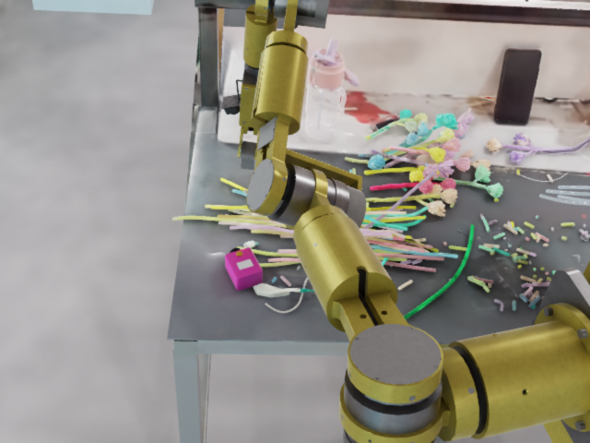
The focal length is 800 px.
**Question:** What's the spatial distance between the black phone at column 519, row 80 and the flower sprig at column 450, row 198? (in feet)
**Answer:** 1.2 feet.

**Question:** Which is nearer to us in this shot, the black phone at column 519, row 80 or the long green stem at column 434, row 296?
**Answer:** The long green stem.

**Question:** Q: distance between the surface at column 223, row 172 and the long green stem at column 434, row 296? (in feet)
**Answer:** 1.6 feet.

